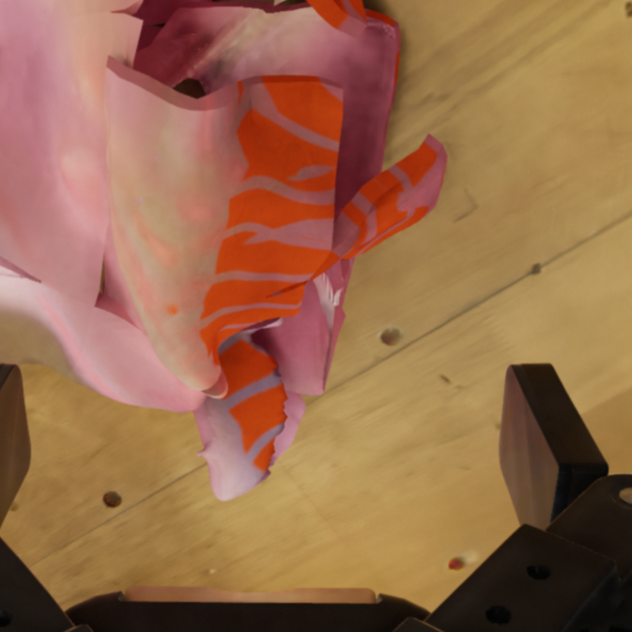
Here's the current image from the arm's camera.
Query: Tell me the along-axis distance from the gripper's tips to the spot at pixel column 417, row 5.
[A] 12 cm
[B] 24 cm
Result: [B] 24 cm
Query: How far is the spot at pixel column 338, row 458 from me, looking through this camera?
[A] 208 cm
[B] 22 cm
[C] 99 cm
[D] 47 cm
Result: [D] 47 cm
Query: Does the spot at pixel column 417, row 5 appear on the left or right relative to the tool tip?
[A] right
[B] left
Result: [A] right
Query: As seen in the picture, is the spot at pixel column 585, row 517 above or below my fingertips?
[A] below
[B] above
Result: [A] below
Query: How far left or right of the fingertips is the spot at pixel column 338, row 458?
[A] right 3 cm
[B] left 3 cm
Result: [A] right 3 cm
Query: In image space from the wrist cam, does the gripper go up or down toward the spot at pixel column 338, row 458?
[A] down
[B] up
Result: [A] down
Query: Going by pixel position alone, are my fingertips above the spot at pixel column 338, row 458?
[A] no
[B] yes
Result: [B] yes
